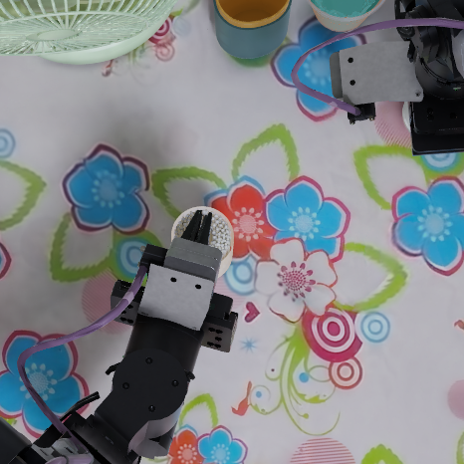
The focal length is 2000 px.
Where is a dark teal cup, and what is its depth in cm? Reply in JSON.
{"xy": [250, 33], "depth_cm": 174.2}
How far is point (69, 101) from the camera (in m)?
1.823
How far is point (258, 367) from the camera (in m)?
1.765
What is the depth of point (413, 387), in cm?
175.8
